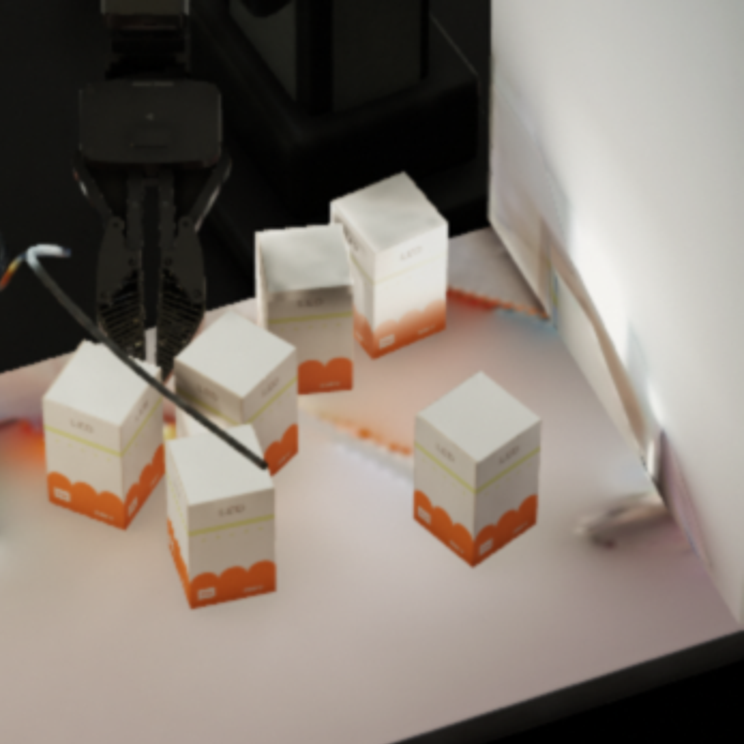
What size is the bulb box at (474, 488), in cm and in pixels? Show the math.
Actual size ≈ 10.9 cm
Endpoints: (471, 565), (480, 371)
Apparent size = √((480 - 471)² + (565 - 371)²) = 194 px
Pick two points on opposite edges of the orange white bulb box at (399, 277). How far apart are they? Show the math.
Actual size ≈ 9.9 cm
Endpoints: (380, 182), (413, 342)
Apparent size = √((413 - 380)² + (342 - 182)²) = 163 px
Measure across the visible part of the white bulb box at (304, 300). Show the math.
Actual size ≈ 9.9 cm
Endpoints: (302, 227), (308, 394)
Apparent size = √((308 - 302)² + (394 - 227)²) = 167 px
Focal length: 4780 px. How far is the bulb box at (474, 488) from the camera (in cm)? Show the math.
Depth = focal length · actual size / apparent size = 4780 · 10.9 / 194 = 268.6 cm
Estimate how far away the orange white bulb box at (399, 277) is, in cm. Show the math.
Depth = focal length · actual size / apparent size = 4780 · 9.9 / 163 = 290.3 cm
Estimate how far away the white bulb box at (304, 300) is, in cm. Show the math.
Depth = focal length · actual size / apparent size = 4780 · 9.9 / 167 = 283.4 cm
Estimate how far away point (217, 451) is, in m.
2.586
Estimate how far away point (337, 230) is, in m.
2.694
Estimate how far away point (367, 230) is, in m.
2.693
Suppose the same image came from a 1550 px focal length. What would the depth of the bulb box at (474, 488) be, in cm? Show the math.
Depth = focal length · actual size / apparent size = 1550 · 10.9 / 194 = 87.1 cm
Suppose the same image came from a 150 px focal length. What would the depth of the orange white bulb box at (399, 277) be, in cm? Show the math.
Depth = focal length · actual size / apparent size = 150 · 9.9 / 163 = 9.1 cm
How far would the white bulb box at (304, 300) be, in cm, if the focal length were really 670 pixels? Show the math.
Depth = focal length · actual size / apparent size = 670 · 9.9 / 167 = 39.7 cm
